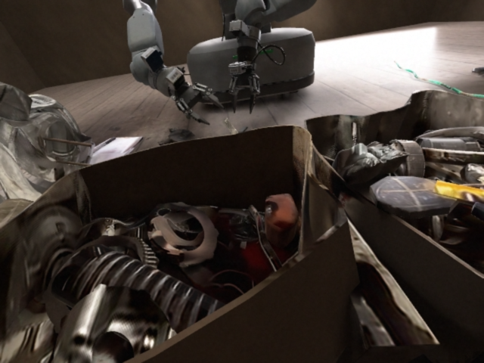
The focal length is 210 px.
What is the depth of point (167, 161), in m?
0.32
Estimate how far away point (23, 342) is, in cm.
20.7
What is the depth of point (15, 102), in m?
0.39
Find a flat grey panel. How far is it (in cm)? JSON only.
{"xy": [418, 195], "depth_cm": 20.4}
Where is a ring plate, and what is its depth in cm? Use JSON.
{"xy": [207, 226], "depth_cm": 32.7}
